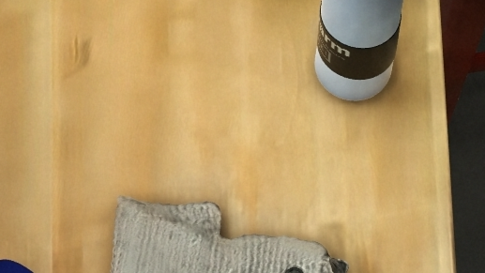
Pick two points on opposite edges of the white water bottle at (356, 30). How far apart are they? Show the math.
Real size ≈ 7.2 cm
Edge pixels: (318, 25), (398, 37)
Apparent size = sqrt((398 - 318)^2 + (37 - 25)^2) = 81 px
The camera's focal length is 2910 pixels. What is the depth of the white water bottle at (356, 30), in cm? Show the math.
Depth = focal length * real size / apparent size = 2910 * 7.2 / 81 = 258.7 cm
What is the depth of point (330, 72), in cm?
263.3
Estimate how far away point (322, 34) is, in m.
2.588
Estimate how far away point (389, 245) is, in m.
2.612
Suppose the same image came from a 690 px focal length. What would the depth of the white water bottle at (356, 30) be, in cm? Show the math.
Depth = focal length * real size / apparent size = 690 * 7.2 / 81 = 61.3 cm
